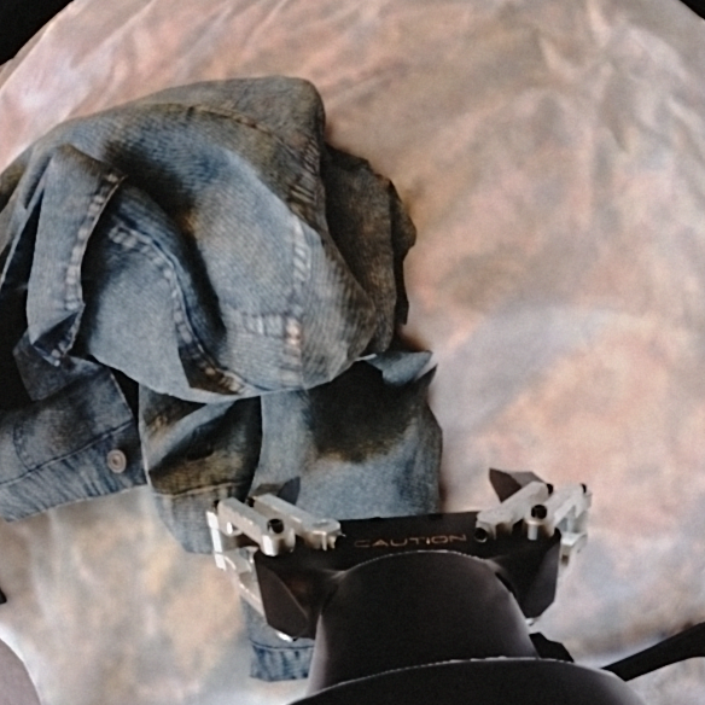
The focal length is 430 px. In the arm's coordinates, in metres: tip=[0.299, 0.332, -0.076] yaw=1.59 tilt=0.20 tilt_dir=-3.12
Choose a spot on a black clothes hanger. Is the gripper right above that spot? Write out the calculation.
Black clothes hanger: pixel (692, 642)
Going straight down, the gripper lands at: (393, 470)
Gap right in the image ≈ 0.264 m
Gap up in the image ≈ -0.192 m
Image right, in the arm's axes = (cos(yaw), sin(yaw)) = (cos(1.59), sin(1.59)) = (-0.019, 1.000)
Image up, in the arm's axes = (-sin(yaw), cos(yaw)) = (-1.000, -0.019)
Move = gap right × image right + gap up × image up = 0.264 × (-0.019, 1.000) + (-0.192) × (-1.000, -0.019) = (0.187, 0.268) m
New position = tip + move = (0.299, 0.332) + (0.187, 0.268) = (0.486, 0.600) m
Length of the move = √(0.187² + 0.268²) = 0.327 m
Lined up (within 0.02 m)? 0.327 ≥ 0.02, so no
